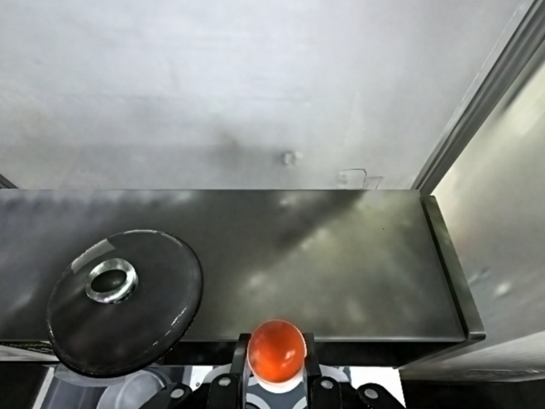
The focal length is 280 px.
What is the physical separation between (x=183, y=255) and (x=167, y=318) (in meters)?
0.051

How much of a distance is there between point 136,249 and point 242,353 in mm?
144

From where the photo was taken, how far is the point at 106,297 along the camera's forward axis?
19.7cm

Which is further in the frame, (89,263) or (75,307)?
(89,263)

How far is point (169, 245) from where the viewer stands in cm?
24.1

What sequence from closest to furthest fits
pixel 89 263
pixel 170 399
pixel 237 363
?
pixel 170 399
pixel 237 363
pixel 89 263

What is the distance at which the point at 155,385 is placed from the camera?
0.549m

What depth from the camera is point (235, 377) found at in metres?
0.120

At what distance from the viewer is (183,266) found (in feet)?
0.753

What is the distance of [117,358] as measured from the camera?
0.627ft

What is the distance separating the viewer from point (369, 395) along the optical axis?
0.348 feet

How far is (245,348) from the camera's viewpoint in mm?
144

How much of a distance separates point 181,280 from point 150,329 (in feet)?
0.130

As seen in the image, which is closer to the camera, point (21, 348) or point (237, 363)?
point (237, 363)

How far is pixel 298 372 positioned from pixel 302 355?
0.034 feet

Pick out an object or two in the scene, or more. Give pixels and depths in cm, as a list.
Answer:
- glass pot lid (152, 302): 21.0 cm
- shaker (279, 372): 12.6 cm

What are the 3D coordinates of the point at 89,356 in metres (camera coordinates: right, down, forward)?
(-0.124, 0.105, 0.192)

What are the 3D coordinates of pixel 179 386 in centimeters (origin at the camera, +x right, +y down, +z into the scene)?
(-3.9, 7.7, 11.6)
